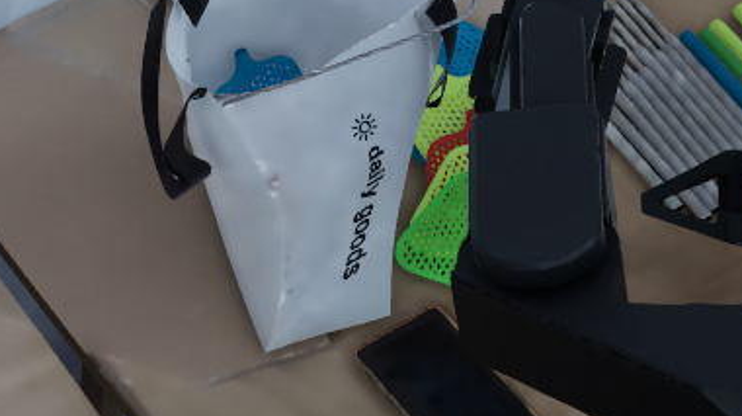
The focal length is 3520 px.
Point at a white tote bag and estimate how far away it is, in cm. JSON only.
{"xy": [336, 163], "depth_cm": 241.3}
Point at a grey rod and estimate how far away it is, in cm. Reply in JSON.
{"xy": [719, 141], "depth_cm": 268.0}
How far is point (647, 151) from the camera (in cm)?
267.0
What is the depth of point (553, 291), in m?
2.117
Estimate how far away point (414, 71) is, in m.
2.424
